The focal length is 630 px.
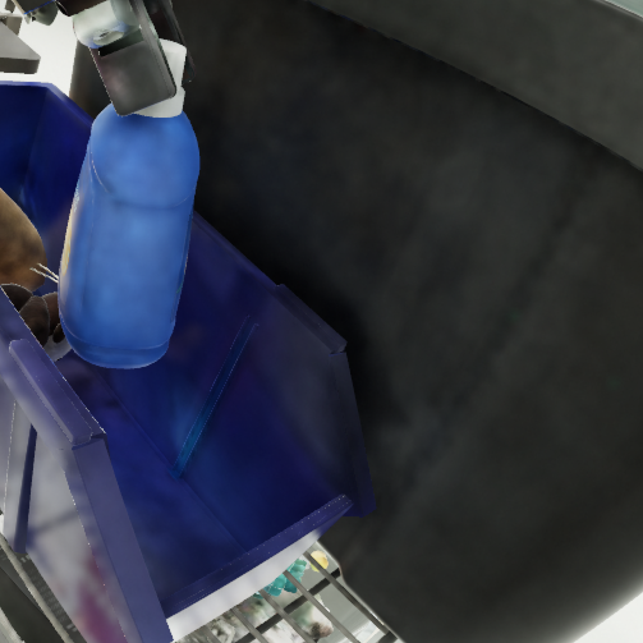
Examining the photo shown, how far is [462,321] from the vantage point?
247mm

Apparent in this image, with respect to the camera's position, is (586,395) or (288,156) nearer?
(586,395)

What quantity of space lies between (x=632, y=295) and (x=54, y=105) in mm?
349

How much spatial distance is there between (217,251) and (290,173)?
1.97 inches

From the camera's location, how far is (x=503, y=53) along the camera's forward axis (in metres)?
0.17

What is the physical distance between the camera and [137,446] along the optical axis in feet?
1.11

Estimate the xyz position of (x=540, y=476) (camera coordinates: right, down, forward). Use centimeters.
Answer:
(8.4, 6.1, 23.0)

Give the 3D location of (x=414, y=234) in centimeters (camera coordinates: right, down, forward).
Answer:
(3.8, -3.5, 25.2)

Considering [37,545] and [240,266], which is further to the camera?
[240,266]

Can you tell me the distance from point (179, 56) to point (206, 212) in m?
0.14

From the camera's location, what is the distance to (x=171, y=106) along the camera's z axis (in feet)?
0.67

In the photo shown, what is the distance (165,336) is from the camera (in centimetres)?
24.1

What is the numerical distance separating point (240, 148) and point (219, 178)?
0.078 ft

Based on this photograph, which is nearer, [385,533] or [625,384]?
[625,384]

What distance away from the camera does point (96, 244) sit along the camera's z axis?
0.21m

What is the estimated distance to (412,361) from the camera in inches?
10.54

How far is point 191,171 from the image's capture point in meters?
0.21
